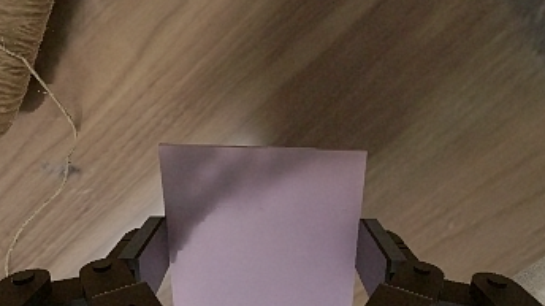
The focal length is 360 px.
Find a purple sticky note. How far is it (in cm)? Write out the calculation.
Pixel: (278, 243)
Endpoints: (168, 232), (357, 239)
Size in pixels = √((357 − 168)² + (239 − 232)²) = 189 px
True size ≈ 7.6 cm
Depth = focal length × true size ÷ size in pixels = 360 × 7.6 ÷ 189 = 14.5 cm
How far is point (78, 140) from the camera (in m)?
0.220
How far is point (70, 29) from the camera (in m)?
0.202
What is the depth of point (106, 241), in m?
0.238
